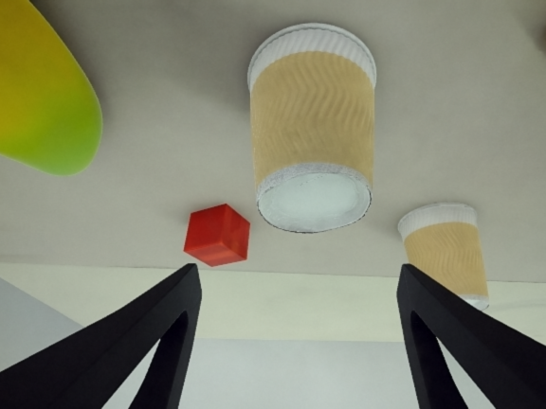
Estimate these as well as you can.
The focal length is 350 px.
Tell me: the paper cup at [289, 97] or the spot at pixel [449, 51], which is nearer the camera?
The paper cup at [289, 97].
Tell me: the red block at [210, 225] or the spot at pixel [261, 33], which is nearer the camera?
The spot at pixel [261, 33].
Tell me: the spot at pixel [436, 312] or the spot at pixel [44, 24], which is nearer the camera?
The spot at pixel [436, 312].
